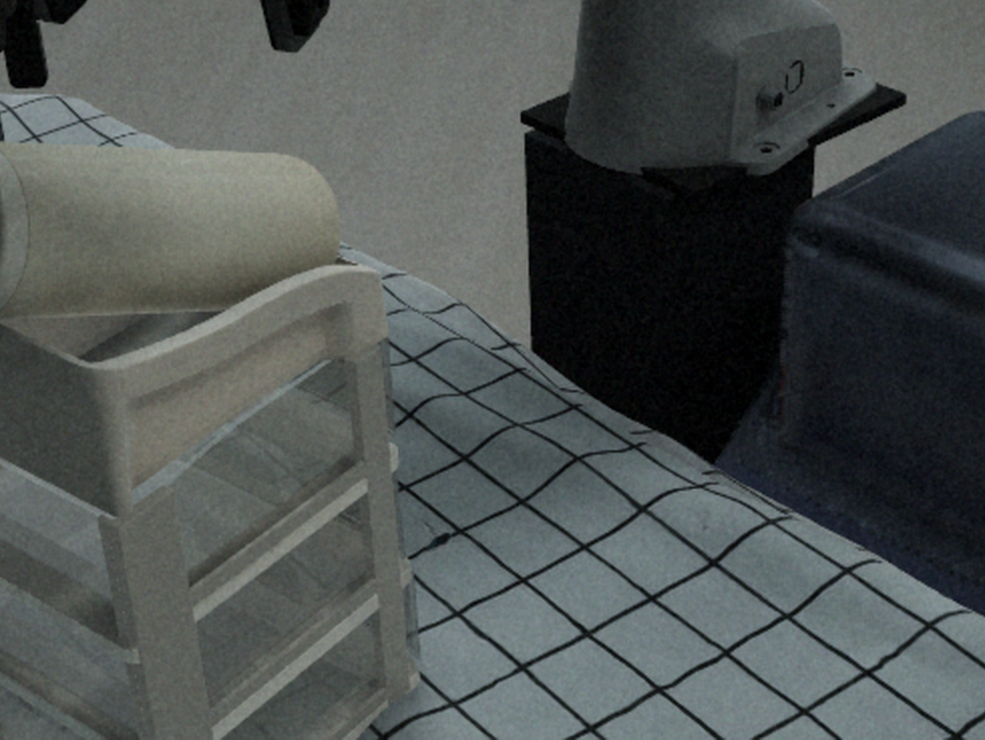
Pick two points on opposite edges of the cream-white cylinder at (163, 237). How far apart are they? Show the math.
Real size ~ 6.2 cm
Endpoints: (162, 149), (164, 313)
Apparent size = sqrt((164 - 162)**2 + (313 - 149)**2) = 164 px
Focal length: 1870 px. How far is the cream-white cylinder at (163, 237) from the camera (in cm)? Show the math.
Distance from the camera = focal length * real size / apparent size = 1870 * 6.2 / 164 = 70.7 cm
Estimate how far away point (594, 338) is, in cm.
133.8
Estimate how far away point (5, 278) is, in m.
0.632
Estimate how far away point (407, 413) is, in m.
1.023
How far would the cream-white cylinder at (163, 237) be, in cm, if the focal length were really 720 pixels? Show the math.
Distance from the camera = focal length * real size / apparent size = 720 * 6.2 / 164 = 27.2 cm
